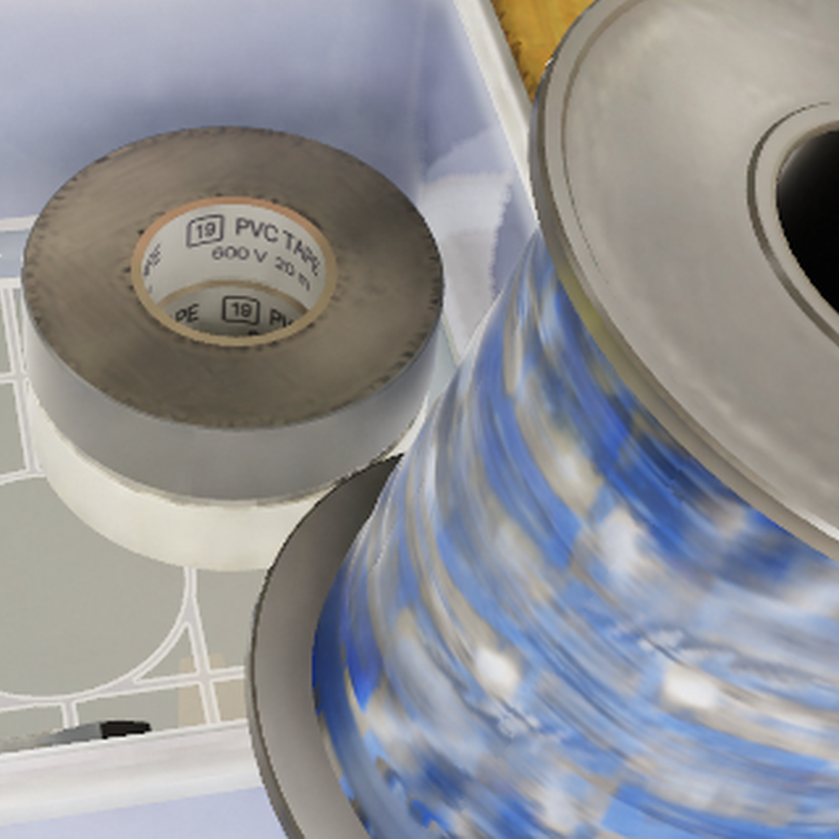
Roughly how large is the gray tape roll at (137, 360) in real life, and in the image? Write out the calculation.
True size ≈ 7.3 cm
Edges: (24, 313), (443, 313)
Apparent size = 443 - 24 = 419 px
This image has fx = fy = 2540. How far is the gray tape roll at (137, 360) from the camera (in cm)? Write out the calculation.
Distance = focal length * true size / apparent size = 2540 * 7.3 / 419 = 44.3 cm
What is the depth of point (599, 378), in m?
0.223
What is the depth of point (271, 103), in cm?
49.0
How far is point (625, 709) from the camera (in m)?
0.233
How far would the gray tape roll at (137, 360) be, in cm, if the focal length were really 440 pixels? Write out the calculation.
Distance = focal length * true size / apparent size = 440 * 7.3 / 419 = 7.7 cm
